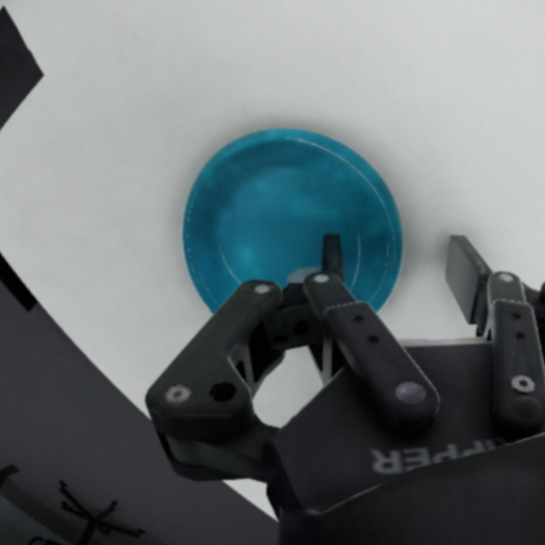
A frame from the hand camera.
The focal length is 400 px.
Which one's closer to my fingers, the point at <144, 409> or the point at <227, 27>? point at <227, 27>
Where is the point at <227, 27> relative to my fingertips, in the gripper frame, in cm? left: 6.9 / up: 9.4 / forward: 0.8
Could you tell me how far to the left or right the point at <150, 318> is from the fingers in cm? left: 12.4
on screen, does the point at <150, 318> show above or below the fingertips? below
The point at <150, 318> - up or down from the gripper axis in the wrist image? down
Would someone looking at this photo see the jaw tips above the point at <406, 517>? yes
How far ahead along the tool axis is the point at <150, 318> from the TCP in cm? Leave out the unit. 1.2
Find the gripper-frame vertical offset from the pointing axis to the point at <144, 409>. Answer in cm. down: 12.6
